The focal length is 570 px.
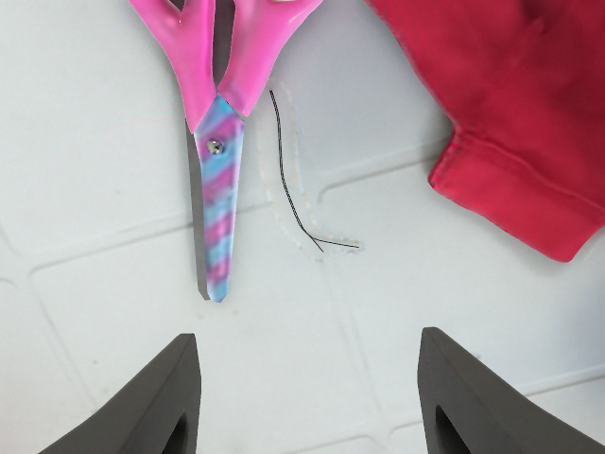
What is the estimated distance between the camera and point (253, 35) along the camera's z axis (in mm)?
145

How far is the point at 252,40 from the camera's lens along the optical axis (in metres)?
0.146

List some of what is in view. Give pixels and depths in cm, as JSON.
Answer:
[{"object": "pink scissors", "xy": [204, 145], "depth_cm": 16.0}]

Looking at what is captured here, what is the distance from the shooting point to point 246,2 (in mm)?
142

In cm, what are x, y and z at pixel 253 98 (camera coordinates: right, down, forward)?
(-1.3, -3.4, 15.3)

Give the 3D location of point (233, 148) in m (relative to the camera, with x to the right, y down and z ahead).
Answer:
(-0.019, -0.022, 0.160)

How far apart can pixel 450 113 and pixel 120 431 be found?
0.124 m

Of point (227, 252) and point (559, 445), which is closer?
point (559, 445)

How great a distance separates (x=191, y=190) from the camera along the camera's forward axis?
0.166 m

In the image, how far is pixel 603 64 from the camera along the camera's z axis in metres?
0.156

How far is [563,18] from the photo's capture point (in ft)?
0.496

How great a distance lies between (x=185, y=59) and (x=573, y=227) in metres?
0.121

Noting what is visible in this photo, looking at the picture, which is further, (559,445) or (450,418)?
(450,418)

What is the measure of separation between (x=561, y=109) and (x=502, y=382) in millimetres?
104

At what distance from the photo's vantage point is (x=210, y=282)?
17.8cm

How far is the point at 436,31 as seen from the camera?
15.0 centimetres

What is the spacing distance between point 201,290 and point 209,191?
0.034m
